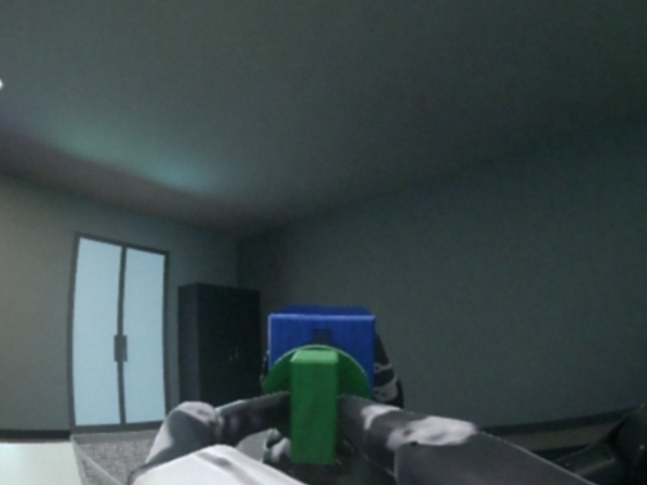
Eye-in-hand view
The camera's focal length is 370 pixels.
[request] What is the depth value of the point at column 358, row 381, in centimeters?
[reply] Approx. 13.6 cm
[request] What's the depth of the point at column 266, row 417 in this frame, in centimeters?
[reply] Approx. 11.1 cm
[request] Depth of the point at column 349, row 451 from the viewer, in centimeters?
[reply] Approx. 22.7 cm
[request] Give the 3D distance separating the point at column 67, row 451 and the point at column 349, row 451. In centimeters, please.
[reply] Approx. 82.4 cm
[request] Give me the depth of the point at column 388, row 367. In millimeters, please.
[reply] Approx. 249 mm
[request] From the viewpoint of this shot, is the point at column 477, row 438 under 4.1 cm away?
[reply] No
